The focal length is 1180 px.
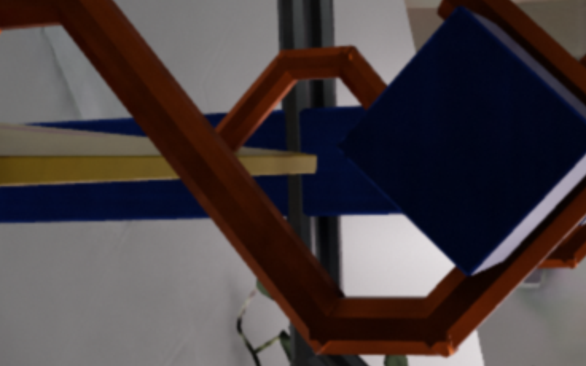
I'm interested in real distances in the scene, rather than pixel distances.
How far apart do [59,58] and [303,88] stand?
316 millimetres

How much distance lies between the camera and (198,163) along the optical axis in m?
0.130

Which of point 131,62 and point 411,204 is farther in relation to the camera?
point 131,62

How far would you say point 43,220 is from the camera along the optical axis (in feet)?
1.097

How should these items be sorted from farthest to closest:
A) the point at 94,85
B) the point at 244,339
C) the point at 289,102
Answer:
the point at 244,339
the point at 94,85
the point at 289,102

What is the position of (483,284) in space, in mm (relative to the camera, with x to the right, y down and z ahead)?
(19, 10, 119)

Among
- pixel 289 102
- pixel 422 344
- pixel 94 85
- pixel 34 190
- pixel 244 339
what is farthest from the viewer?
pixel 244 339

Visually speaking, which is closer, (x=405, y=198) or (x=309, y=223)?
(x=405, y=198)

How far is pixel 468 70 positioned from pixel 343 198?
7.90 inches

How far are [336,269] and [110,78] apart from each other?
0.199m

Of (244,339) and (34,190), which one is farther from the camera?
(244,339)

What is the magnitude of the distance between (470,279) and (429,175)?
0.79 inches

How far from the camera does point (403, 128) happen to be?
10.5 centimetres

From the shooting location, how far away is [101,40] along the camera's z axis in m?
0.134

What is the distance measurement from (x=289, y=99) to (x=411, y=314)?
0.188 meters

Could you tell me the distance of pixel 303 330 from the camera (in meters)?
0.127

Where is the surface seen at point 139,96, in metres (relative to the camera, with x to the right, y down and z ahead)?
(-0.017, -0.010, 0.133)

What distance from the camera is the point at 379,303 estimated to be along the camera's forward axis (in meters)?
0.125

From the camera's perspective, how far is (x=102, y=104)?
0.637 metres

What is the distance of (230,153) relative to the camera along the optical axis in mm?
132

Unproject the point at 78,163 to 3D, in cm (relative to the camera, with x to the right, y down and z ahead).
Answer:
(-3.1, -0.3, 17.1)

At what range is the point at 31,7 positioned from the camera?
0.450ft
